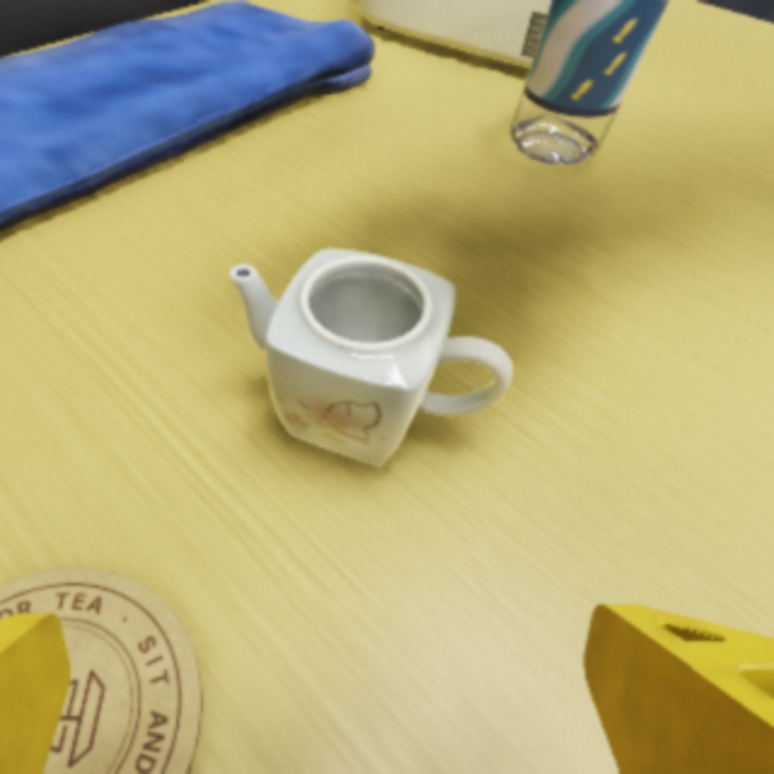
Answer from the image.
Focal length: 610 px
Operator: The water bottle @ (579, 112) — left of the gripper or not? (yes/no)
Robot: no
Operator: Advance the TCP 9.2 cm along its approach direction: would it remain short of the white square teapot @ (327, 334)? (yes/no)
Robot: yes
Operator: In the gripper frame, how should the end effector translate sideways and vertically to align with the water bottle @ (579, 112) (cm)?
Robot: 16.5 cm to the right, 8.4 cm up
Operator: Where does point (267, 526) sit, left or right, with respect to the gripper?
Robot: left
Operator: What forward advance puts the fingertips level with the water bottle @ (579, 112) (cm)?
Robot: 34.1 cm
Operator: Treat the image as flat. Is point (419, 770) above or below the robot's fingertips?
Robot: below
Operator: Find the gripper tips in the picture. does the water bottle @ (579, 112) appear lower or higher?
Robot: higher
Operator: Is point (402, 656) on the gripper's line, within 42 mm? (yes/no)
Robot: no
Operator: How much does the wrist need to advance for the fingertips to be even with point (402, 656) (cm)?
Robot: 8.2 cm
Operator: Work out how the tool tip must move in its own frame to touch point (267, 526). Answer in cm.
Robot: 1.9 cm to the left, 6.7 cm down, 12.3 cm forward
